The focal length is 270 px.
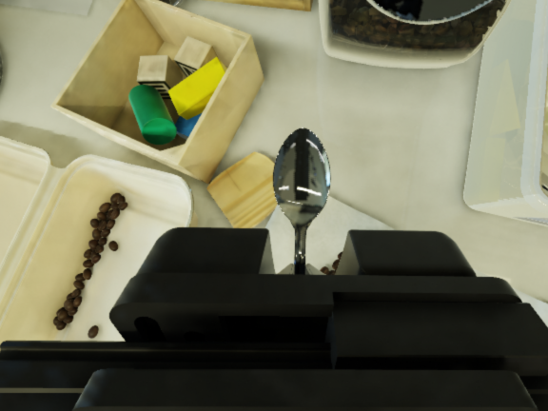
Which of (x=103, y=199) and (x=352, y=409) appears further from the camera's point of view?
(x=103, y=199)

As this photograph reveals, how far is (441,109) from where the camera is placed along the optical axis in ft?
0.866

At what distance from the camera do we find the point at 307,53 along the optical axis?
300 millimetres

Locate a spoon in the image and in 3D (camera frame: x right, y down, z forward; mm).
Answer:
(303,146), at (18, -34, 157)

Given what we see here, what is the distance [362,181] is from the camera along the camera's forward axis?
264 millimetres

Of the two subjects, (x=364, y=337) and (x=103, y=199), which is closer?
(x=364, y=337)

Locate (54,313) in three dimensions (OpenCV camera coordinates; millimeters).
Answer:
(-203, 102, 282)

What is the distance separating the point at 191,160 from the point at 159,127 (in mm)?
48

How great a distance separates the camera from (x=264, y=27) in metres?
0.314

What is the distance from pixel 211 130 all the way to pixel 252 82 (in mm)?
73

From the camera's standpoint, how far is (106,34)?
26.7 centimetres

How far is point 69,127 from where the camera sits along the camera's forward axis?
1.074ft

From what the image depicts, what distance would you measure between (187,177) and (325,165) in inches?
7.17

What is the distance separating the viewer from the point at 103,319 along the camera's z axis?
267mm

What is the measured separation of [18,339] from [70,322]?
37mm

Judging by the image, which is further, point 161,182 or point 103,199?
point 103,199

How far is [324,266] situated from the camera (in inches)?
9.75

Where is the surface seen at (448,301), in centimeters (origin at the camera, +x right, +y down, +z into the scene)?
(2.6, 1.4, 3.7)
